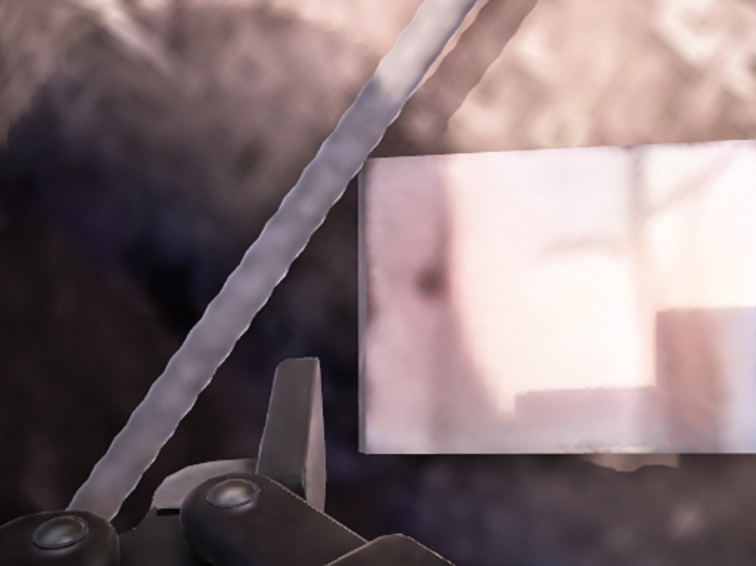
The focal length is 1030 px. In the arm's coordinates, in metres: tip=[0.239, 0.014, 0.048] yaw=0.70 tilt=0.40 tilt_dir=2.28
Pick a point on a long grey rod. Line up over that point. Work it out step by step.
Long grey rod: at (358, 139)
Spot straight below the gripper: (575, 364)
Error right in the picture ≈ -0.037 m
Error up in the picture ≈ 0.042 m
Picture right, in the arm's axes = (cos(yaw), sin(yaw)) = (cos(0.70), sin(0.70)) = (0.765, 0.644)
Picture up, in the arm's axes = (-sin(yaw), cos(yaw)) = (-0.644, 0.765)
Move = error right × picture right + error up × picture up = -0.037 × (0.765, 0.644) + 0.042 × (-0.644, 0.765) = (-0.055, 0.008) m
New position = tip + move = (0.239, 0.014) + (-0.055, 0.008) = (0.184, 0.022) m
Length of the move = √((-0.055)² + 0.008²) = 0.056 m
Lined up before moving (within 0.02 m)? 0.056 ≥ 0.02, so no
